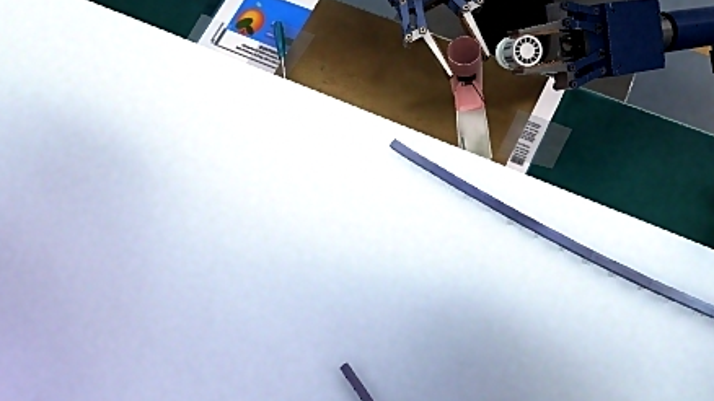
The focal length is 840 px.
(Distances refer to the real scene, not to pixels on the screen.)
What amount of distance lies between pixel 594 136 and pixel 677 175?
0.113 metres

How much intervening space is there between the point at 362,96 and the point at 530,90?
0.746ft

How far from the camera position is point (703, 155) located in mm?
1044

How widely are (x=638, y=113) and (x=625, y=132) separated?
3.3 centimetres

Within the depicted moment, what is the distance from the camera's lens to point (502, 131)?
3.608ft

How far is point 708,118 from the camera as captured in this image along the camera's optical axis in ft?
6.256

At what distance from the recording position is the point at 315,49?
1.194 metres

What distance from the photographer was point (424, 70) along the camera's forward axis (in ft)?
3.782

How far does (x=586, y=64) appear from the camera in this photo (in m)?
0.906

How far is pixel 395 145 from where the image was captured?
53.9cm

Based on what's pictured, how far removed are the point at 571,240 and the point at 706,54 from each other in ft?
5.480

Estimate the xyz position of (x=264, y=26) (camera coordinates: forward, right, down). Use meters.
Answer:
(1.224, -0.134, -0.253)

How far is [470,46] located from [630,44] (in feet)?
0.587

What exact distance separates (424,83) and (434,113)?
1.88 inches

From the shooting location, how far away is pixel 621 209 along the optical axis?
1.036 metres

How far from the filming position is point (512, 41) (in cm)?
88.4

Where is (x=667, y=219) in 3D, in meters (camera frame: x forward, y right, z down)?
(1.022, 0.380, 0.023)

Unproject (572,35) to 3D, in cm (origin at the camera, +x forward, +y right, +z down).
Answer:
(92.5, 24.0, -18.4)
